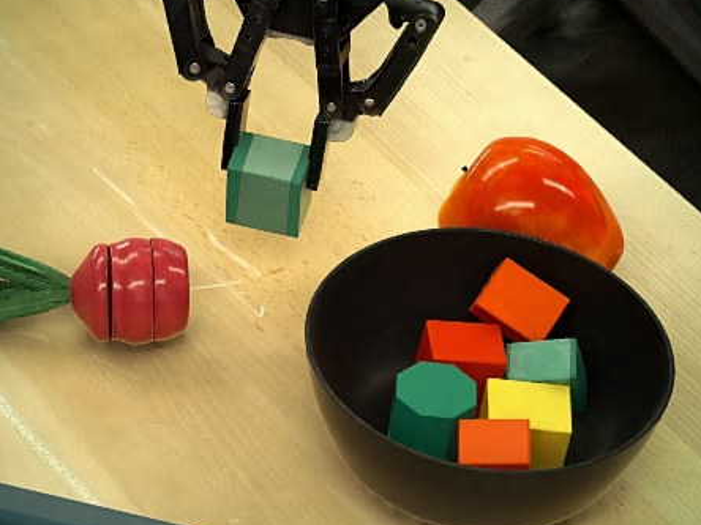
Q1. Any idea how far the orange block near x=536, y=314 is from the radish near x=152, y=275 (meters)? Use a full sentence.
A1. The orange block near x=536, y=314 and the radish near x=152, y=275 sit about 0.18 metres from each other.

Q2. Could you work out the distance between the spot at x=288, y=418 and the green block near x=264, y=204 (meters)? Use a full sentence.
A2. The distance separating the spot at x=288, y=418 and the green block near x=264, y=204 is roughly 0.11 metres.

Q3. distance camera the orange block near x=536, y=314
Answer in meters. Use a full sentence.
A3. The orange block near x=536, y=314 has a depth from the camera of 1.44 metres.

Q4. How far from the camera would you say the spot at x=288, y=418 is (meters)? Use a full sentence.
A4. Relative to the camera, the spot at x=288, y=418 sits at a depth of 1.44 metres.

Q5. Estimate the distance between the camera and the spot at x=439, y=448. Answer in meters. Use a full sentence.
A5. The spot at x=439, y=448 is at a depth of 1.40 metres.

